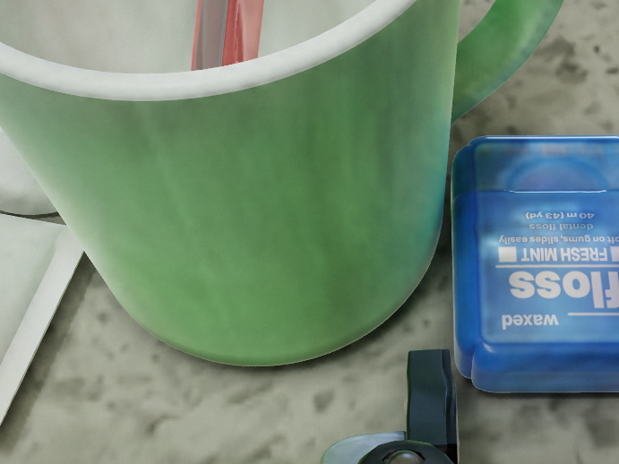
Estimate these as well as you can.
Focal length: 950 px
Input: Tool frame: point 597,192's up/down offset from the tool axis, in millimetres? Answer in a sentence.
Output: Relative to where the jaws point in the wrist view, point 597,192 is 31 mm up.
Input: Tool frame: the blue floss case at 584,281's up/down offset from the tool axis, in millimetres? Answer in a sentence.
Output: Relative to where the jaws point in the wrist view, the blue floss case is 18 mm up.
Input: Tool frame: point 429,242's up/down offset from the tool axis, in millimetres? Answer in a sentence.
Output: Relative to where the jaws point in the wrist view, point 429,242 is 23 mm up.
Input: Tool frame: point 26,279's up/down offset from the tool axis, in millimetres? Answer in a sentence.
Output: Relative to where the jaws point in the wrist view, point 26,279 is 15 mm up.
